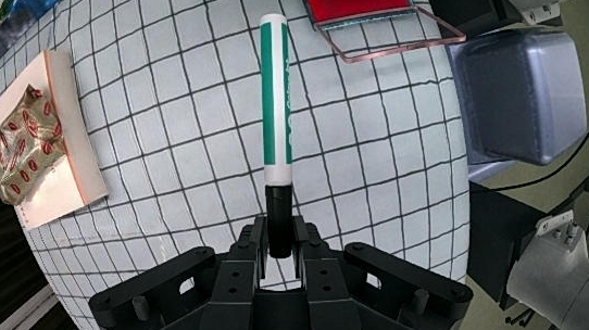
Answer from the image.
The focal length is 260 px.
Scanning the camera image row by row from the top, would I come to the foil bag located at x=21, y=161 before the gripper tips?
Yes.

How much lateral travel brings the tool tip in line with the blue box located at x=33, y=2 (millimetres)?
Roughly 343 millimetres left.

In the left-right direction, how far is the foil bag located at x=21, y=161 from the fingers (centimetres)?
It comes to 29.0 centimetres left.

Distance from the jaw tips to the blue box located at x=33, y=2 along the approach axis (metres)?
0.084 metres more.

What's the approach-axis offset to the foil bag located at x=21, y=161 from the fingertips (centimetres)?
4.6 centimetres along the approach axis.

